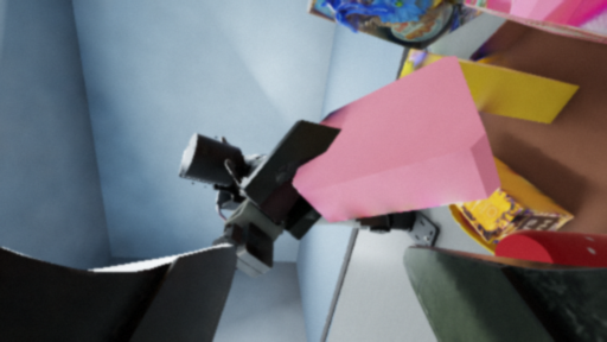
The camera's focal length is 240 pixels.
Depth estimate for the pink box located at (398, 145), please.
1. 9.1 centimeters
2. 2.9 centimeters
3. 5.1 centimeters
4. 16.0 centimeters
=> 4
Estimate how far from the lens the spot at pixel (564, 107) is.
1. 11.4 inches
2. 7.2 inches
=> 1
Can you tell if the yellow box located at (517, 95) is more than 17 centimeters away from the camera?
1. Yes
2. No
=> 1
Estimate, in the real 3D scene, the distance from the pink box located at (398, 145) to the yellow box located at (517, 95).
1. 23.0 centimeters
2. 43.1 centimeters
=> 1
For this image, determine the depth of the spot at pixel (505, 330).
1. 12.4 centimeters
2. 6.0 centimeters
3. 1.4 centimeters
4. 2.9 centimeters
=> 2
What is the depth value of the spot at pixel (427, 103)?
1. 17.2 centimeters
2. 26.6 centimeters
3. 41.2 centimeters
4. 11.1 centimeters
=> 1
